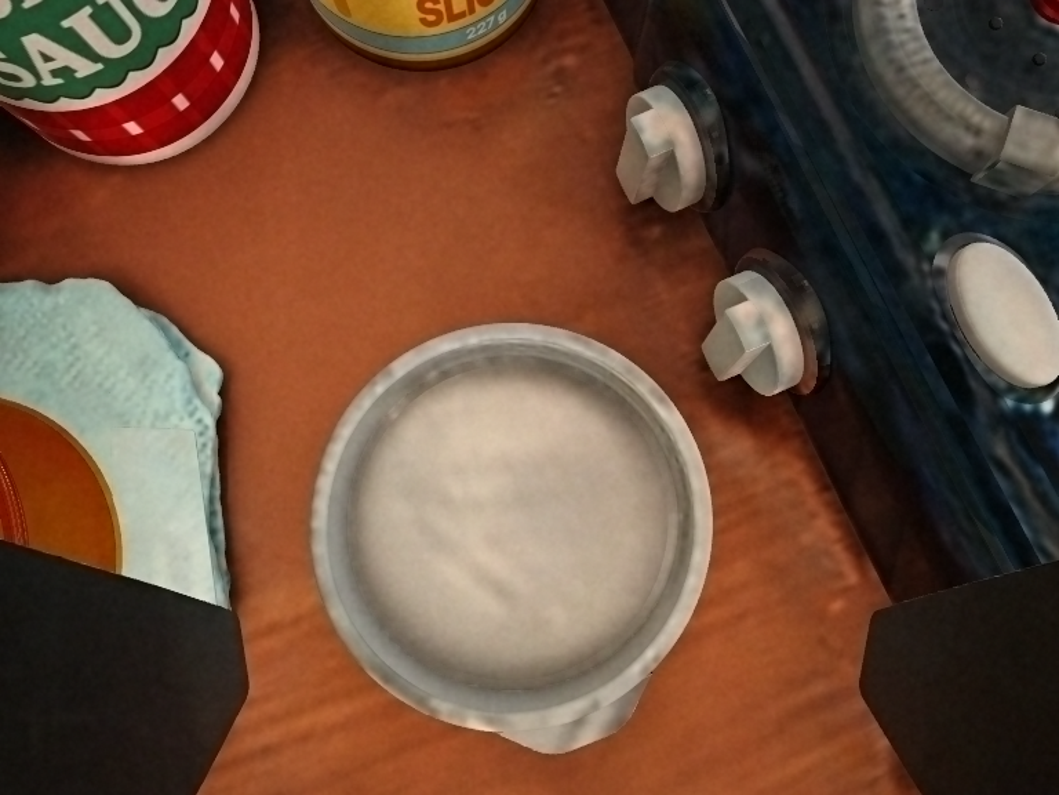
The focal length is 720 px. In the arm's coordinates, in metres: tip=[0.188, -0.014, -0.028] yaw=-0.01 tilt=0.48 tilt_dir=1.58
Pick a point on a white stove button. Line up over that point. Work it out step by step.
White stove button: at (1022, 351)
Where the gripper would land: (547, 600)
Error right in the picture ≈ 0.090 m
Error up in the picture ≈ 0.046 m
Picture right, in the arm's axes = (cos(yaw), sin(yaw)) = (cos(-0.01), sin(-0.01)) = (1.000, -0.010)
Picture up, in the arm's axes = (-sin(yaw), cos(yaw)) = (0.010, 1.000)
Move = error right × picture right + error up × picture up = 0.090 × (1.000, -0.010) + 0.046 × (0.010, 1.000) = (0.090, 0.045) m
New position = tip + move = (0.188, -0.014) + (0.090, 0.045) = (0.278, 0.031) m
Distance to move = √(0.090² + 0.045²) = 0.101 m
Already lined up (within 0.02 m)? 0.101 ≥ 0.02, so no
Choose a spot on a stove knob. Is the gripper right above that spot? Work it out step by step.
Stove knob: at (672, 173)
Where the gripper would land: (547, 600)
Error right in the picture ≈ 0.028 m
Error up in the picture ≈ 0.091 m
Picture right, in the arm's axes = (cos(yaw), sin(yaw)) = (cos(-0.01), sin(-0.01)) = (1.000, -0.010)
Picture up, in the arm's axes = (-sin(yaw), cos(yaw)) = (0.010, 1.000)
Move = error right × picture right + error up × picture up = 0.028 × (1.000, -0.010) + 0.091 × (0.010, 1.000) = (0.029, 0.091) m
New position = tip + move = (0.188, -0.014) + (0.029, 0.091) = (0.217, 0.077) m
Distance to move = √(0.029² + 0.091²) = 0.096 m
Lined up (within 0.02 m)? 0.096 ≥ 0.02, so no
